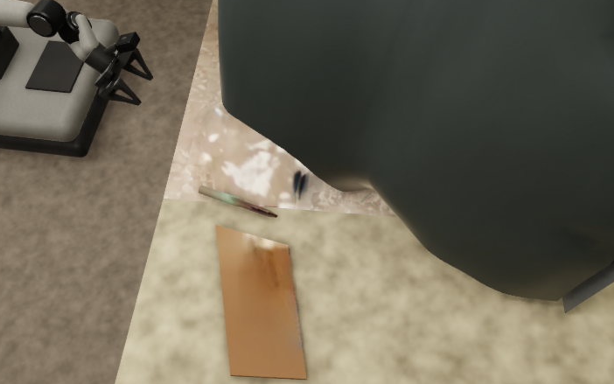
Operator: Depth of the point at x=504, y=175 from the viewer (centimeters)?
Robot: About 50.9 cm from the camera.
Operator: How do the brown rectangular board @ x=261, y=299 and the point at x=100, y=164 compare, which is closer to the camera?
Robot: The brown rectangular board @ x=261, y=299, by the look of it.
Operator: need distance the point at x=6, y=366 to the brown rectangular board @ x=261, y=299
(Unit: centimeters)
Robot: Straight line: 110.3 cm.
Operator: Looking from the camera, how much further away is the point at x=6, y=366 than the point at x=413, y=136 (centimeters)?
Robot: It's 86.0 cm farther away.
